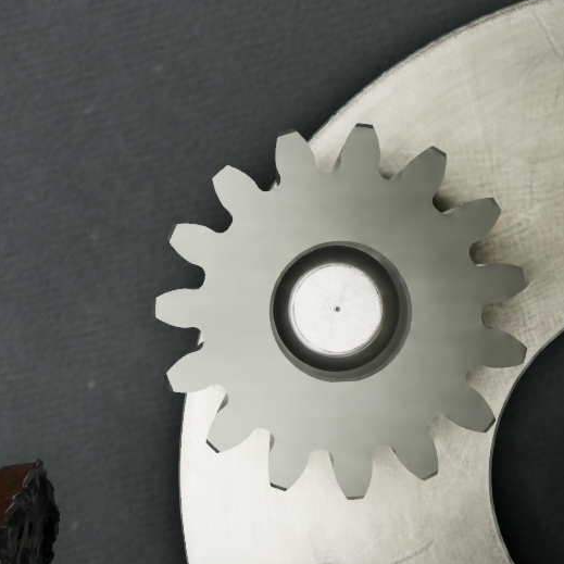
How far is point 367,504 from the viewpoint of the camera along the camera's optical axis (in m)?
0.140

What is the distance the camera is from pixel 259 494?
0.140 metres

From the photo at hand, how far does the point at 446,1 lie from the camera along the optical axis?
148mm

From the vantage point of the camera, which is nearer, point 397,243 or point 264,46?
point 397,243

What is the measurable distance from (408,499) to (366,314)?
0.124 feet

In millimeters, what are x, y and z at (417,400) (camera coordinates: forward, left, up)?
(113, -15, -13)

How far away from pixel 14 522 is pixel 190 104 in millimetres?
79

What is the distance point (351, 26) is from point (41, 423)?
0.074 meters

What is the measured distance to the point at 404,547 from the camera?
14.0 cm

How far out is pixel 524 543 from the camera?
0.148 meters

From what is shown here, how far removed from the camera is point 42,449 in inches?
5.81

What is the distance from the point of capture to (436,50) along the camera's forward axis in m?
0.140

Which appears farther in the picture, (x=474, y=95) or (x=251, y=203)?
(x=474, y=95)

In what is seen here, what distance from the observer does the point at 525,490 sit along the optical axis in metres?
0.148

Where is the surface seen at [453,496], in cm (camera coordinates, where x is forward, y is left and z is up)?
(14.0, -2.4, -3.0)

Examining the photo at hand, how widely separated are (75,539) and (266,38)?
3.11 inches
